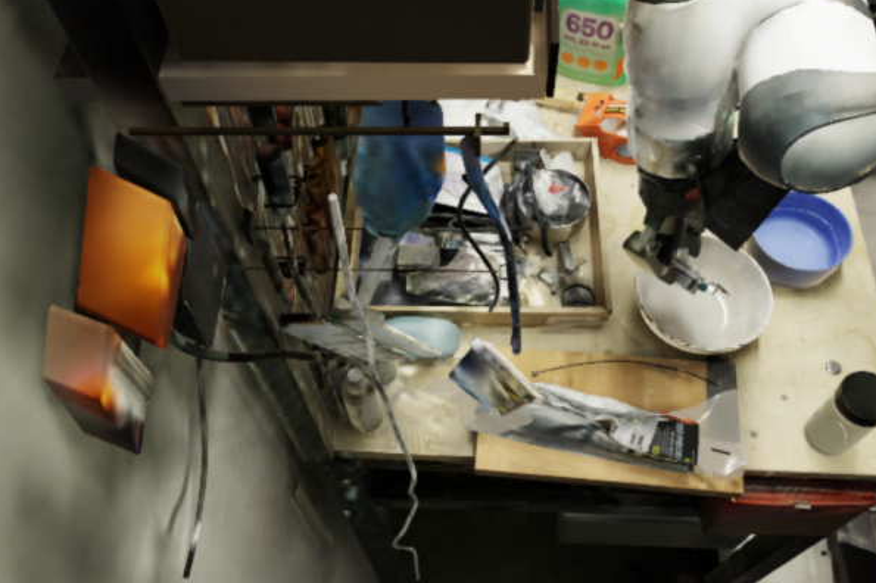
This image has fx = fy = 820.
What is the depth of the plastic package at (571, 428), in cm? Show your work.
True size ≈ 27.7 cm
Endpoints: (459, 425), (743, 435)
Size in pixels = √((743 − 459)² + (435 − 425)²) = 284 px
Depth = focal length × true size / size in pixels = 820 × 27.7 / 284 = 80.0 cm
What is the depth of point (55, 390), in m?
0.379
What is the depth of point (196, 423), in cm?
58.5
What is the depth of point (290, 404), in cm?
71.3
